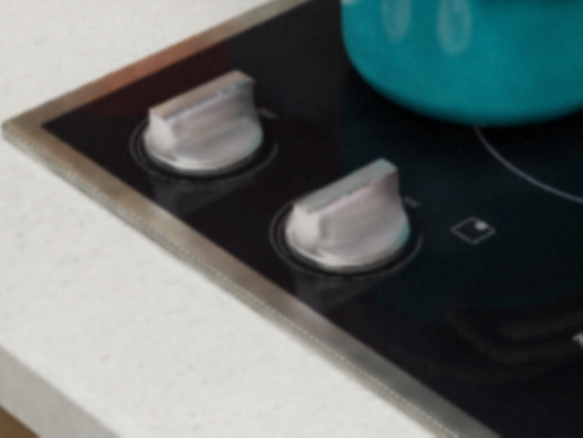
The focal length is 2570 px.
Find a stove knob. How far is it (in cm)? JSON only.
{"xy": [338, 224], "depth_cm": 83.9}
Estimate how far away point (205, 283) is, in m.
0.839
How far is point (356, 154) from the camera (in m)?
0.895
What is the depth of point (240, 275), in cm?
83.5
